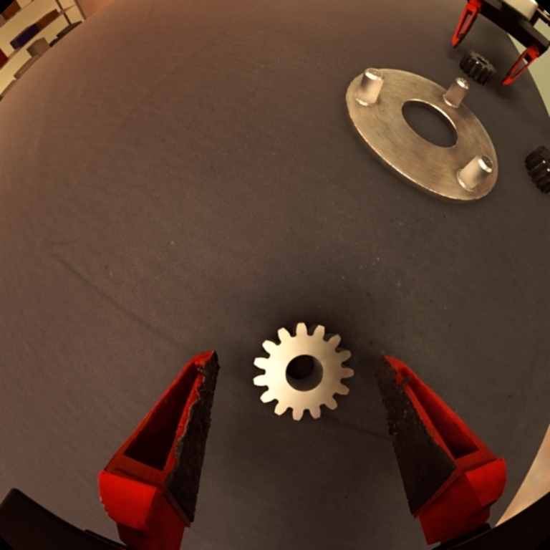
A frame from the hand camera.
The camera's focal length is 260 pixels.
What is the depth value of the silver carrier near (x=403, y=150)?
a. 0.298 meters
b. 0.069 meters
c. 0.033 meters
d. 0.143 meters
d. 0.143 meters
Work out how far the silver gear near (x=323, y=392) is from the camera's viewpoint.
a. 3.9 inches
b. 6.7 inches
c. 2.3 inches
a. 3.9 inches
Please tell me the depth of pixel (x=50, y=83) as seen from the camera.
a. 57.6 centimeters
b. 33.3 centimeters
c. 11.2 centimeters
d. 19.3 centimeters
d. 19.3 centimeters
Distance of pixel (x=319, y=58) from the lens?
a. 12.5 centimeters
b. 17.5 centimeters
b. 17.5 centimeters
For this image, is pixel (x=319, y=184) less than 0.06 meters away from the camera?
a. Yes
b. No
b. No
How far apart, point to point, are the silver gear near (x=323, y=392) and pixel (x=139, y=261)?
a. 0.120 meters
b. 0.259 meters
a. 0.120 meters
